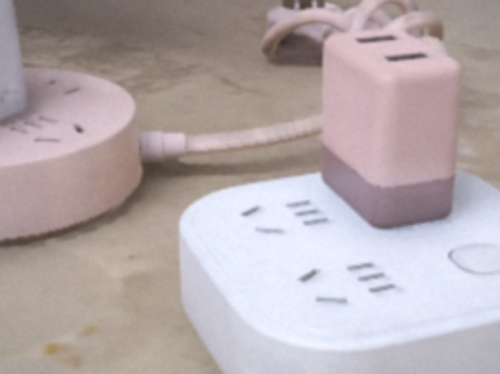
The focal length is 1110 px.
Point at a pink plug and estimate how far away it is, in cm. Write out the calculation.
Location: (371, 155)
Opposite edges: (389, 228), (392, 28)
Apparent size = sqrt((392 - 389)^2 + (228 - 28)^2) = 200 px
Real size ≈ 5.8 cm
Distance = focal length * real size / apparent size = 1110 * 5.8 / 200 = 32.2 cm
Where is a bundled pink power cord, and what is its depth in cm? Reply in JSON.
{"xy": [300, 31], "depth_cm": 52.5}
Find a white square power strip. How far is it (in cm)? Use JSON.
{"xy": [346, 355], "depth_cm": 25.1}
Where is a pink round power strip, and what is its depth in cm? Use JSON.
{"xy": [60, 138], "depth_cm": 36.0}
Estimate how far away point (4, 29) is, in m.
0.359
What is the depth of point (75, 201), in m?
0.358
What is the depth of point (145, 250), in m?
0.355
